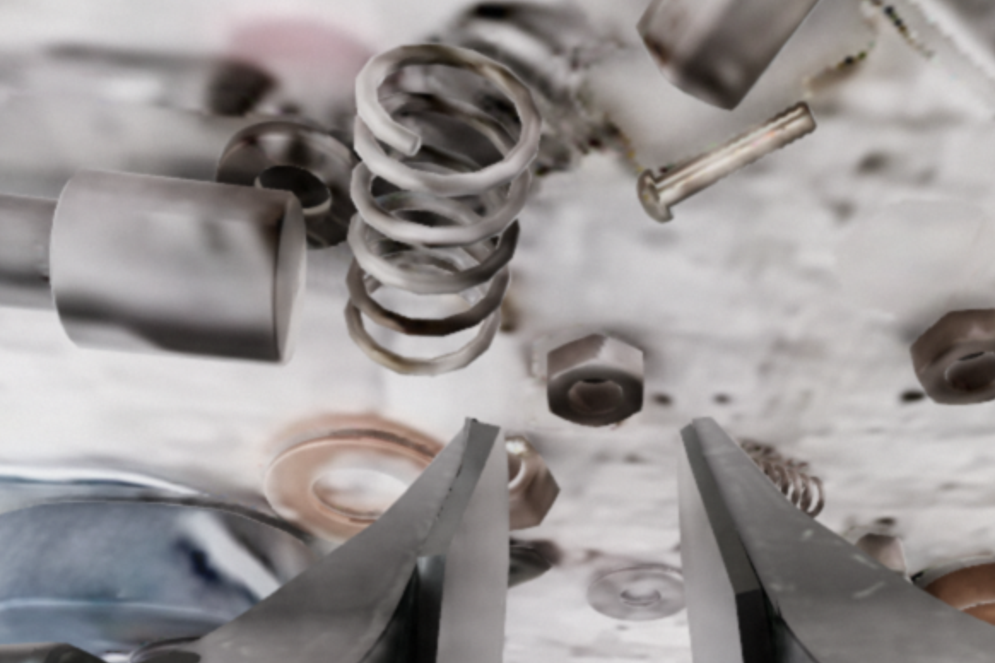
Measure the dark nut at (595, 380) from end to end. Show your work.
Real size ~ 1.3 cm
Opposite edges: (547, 380), (644, 380)
Size in the image = 644 - 547 = 97 px
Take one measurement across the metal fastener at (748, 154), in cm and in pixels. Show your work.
Real size ~ 2.0 cm
Opposite edges: (641, 203), (816, 124)
Size in the image = sqrt((816 - 641)**2 + (203 - 124)**2) = 192 px
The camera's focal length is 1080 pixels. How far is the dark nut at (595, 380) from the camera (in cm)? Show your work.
Depth = focal length * real size / size in the image = 1080 * 1.3 / 97 = 14.5 cm
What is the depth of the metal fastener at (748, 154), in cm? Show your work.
Depth = focal length * real size / size in the image = 1080 * 2.0 / 192 = 11.2 cm
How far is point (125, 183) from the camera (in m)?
0.11
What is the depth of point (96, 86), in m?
0.12
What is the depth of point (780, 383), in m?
0.16
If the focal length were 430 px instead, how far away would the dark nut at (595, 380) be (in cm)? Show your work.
Depth = focal length * real size / size in the image = 430 * 1.3 / 97 = 5.8 cm
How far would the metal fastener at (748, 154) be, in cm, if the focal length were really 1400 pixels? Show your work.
Depth = focal length * real size / size in the image = 1400 * 2.0 / 192 = 14.6 cm
